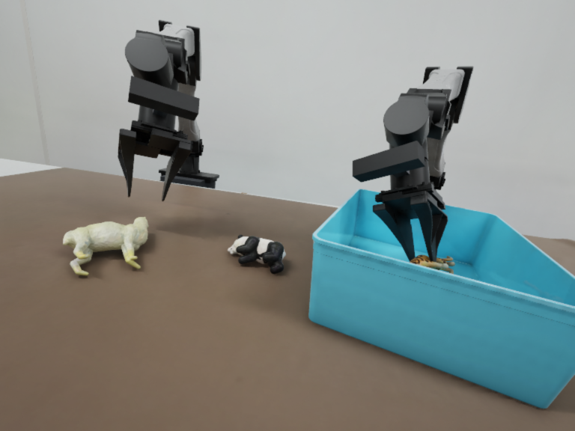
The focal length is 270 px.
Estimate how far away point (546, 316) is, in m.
0.208
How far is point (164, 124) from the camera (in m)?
0.441
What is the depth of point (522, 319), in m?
0.216
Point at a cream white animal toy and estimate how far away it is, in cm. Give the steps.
Pixel: (84, 239)
Endpoints: (73, 252), (145, 242)
Size in the image = √((145 - 73)² + (252 - 242)²) = 73 px
Real size ≈ 9.4 cm
Distance = focal length · real size / size in the image = 270 · 9.4 / 73 = 34.8 cm
